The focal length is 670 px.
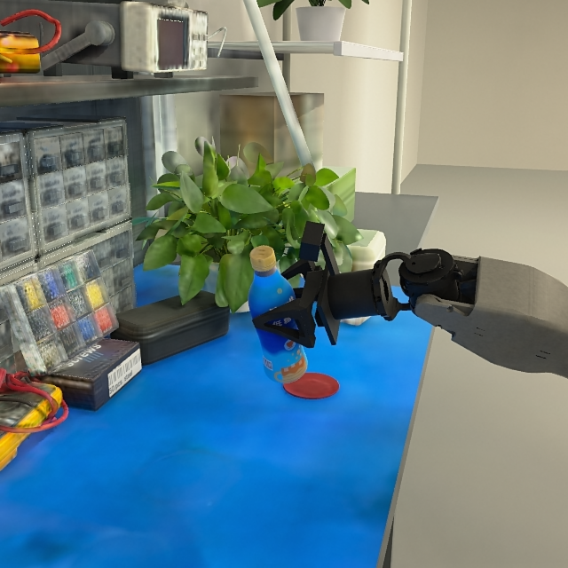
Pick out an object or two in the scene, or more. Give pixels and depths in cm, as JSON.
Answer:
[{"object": "green plant", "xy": [265, 210], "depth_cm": 116.9}, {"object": "clear assortment box", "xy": [66, 295], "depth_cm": 98.3}, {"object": "grey drawer cabinet", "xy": [60, 185], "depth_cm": 101.9}, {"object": "red round coaster", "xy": [304, 389], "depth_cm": 101.0}]

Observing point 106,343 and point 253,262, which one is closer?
point 253,262

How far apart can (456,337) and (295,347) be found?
8.51 inches

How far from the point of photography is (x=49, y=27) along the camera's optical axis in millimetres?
914

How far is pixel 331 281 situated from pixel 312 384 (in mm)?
272

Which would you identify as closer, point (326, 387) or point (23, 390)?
point (23, 390)

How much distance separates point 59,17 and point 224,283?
1.571ft

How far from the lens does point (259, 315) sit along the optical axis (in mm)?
826

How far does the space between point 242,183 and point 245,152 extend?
161 millimetres

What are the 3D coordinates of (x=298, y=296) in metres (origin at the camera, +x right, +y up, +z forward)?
(0.019, -0.017, 0.876)

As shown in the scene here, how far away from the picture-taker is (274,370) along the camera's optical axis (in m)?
0.893

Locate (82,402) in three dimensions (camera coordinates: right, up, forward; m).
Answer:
(-0.284, -0.168, 0.942)

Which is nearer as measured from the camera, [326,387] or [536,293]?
[536,293]

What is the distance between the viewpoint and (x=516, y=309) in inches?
28.46

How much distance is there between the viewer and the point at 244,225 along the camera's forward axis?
124.1 cm

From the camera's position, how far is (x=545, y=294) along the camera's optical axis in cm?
74.8

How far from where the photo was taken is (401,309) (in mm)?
825

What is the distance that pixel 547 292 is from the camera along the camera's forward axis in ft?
2.464
